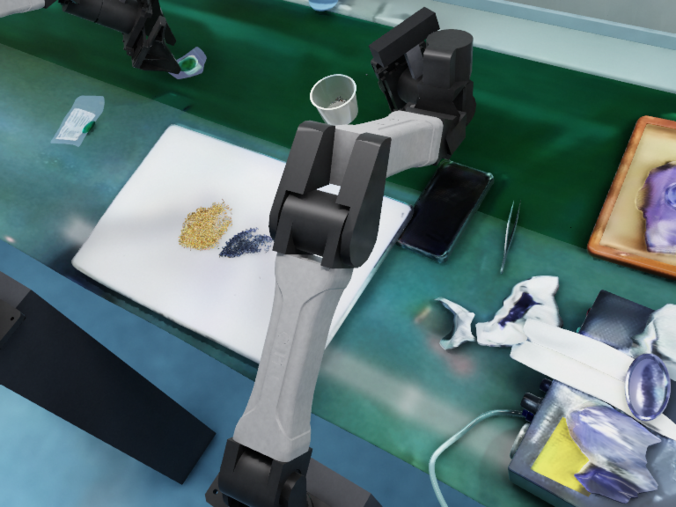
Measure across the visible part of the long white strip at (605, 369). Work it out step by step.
Actual size ≈ 5.9 cm
Opposite edges: (592, 396), (616, 349)
Size in pixels = sqrt((616 - 592)^2 + (396 - 349)^2) = 53 px
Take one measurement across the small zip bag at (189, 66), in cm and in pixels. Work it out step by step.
Actual size ≈ 6.9 cm
Opposite edges: (174, 77), (205, 55)
Size in pixels = sqrt((205 - 174)^2 + (77 - 55)^2) = 38 px
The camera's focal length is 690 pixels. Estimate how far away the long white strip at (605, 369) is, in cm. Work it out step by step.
Distance = focal length * actual size / size in pixels = 690 * 5.9 / 53 = 76.8 cm
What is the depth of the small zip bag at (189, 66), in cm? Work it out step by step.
Distance = focal length * actual size / size in pixels = 690 * 6.9 / 38 = 125.3 cm
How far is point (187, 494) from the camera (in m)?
1.612
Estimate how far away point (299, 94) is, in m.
1.134
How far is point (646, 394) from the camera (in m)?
0.698
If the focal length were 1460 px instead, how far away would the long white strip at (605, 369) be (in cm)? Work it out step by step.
Distance = focal length * actual size / size in pixels = 1460 * 5.9 / 53 = 162.5 cm
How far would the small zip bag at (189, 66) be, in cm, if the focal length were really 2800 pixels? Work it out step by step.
Distance = focal length * actual size / size in pixels = 2800 * 6.9 / 38 = 508.4 cm
